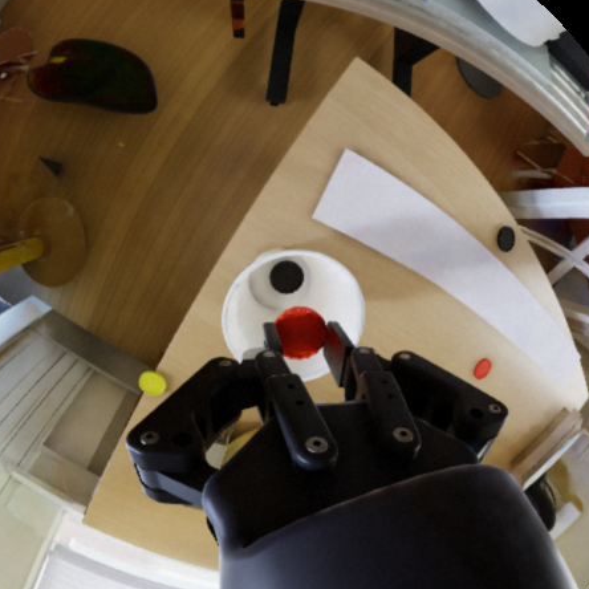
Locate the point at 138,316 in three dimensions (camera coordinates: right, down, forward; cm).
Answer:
(-57.9, 7.5, 101.9)

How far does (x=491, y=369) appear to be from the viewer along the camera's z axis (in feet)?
1.25

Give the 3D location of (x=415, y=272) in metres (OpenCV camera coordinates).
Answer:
(0.133, -0.026, 0.313)

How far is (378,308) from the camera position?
31.9 cm

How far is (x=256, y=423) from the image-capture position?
34.5 cm

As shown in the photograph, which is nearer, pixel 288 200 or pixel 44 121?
pixel 288 200

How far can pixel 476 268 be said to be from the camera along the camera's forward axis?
12.70 inches

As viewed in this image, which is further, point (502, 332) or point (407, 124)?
point (502, 332)

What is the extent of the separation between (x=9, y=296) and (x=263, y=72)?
1.35 metres

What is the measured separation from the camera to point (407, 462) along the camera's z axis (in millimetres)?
71

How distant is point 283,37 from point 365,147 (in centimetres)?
80.0

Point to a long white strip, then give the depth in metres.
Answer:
(437,250), 0.308 metres

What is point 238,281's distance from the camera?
0.568ft

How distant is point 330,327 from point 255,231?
145 mm

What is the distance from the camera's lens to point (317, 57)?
0.84 metres

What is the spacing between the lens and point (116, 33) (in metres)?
0.68

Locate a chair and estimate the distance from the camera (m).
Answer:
(557,203), 0.316 m

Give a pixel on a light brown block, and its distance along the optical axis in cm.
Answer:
[567,434], 42.3 cm

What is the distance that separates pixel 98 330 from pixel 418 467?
48.77 inches
